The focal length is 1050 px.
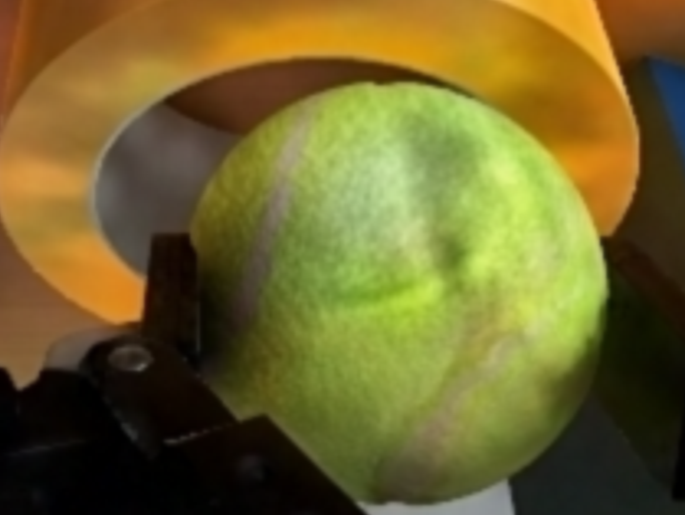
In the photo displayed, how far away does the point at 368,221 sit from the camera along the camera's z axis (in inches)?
5.44

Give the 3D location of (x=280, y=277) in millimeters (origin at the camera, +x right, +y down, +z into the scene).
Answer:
(-8, 2, 140)

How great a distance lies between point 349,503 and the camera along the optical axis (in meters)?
0.092

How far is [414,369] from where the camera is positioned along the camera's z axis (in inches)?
5.43

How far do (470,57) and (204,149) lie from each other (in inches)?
3.62

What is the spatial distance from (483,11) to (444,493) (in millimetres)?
67

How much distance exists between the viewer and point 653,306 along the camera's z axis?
0.147 meters

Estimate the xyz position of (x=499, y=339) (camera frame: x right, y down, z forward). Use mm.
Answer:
(19, 10, 140)

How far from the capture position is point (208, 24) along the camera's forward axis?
151 mm

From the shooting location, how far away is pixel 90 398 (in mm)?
116

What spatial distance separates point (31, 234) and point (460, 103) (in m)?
0.086

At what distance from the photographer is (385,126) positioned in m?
0.146

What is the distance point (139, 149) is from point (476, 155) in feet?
0.315

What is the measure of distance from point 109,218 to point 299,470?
0.368ft

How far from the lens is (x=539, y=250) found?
143 millimetres

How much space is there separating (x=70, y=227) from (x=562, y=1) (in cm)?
9.4

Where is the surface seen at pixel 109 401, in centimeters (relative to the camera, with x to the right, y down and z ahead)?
(-2.4, 1.5, 11.1)

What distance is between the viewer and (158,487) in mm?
101
